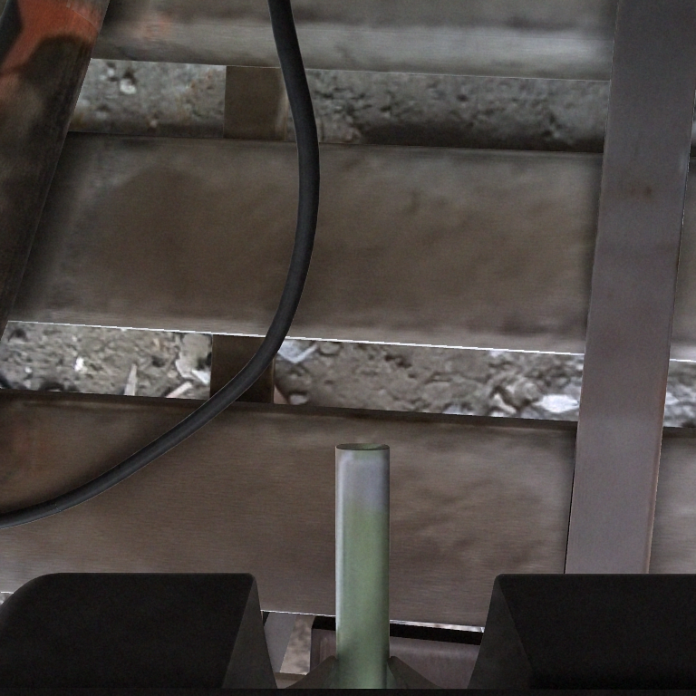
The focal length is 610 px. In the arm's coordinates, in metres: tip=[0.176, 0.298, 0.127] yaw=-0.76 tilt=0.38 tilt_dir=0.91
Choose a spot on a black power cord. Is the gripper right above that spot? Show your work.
Black power cord: at (121, 471)
Spot straight below the gripper: (366, 570)
Error right in the image ≈ -0.083 m
Error up in the image ≈ 0.037 m
Image right, in the arm's axes = (cos(yaw), sin(yaw)) = (cos(-0.76), sin(-0.76)) = (0.725, -0.689)
Image up, in the arm's axes = (-sin(yaw), cos(yaw)) = (0.689, 0.725)
Move = error right × image right + error up × image up = -0.083 × (0.725, -0.689) + 0.037 × (0.689, 0.725) = (-0.035, 0.084) m
Goal = tip + move = (0.176, 0.298) + (-0.035, 0.084) = (0.141, 0.382) m
Distance to move = √((-0.035)² + 0.084²) = 0.091 m
Lined up (within 0.02 m)? 0.091 ≥ 0.02, so no
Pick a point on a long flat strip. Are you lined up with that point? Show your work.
Long flat strip: at (645, 205)
Spot straight below the gripper: (366, 570)
Error right in the image ≈ 0.091 m
Error up in the image ≈ 0.124 m
Image right, in the arm's axes = (cos(yaw), sin(yaw)) = (cos(-0.76), sin(-0.76)) = (0.725, -0.689)
Image up, in the arm's axes = (-sin(yaw), cos(yaw)) = (0.689, 0.725)
Move = error right × image right + error up × image up = 0.091 × (0.725, -0.689) + 0.124 × (0.689, 0.725) = (0.151, 0.027) m
Goal = tip + move = (0.176, 0.298) + (0.151, 0.027) = (0.327, 0.325) m
Distance to move = √(0.151² + 0.027²) = 0.153 m
Lined up (within 0.02 m)? 0.153 ≥ 0.02, so no
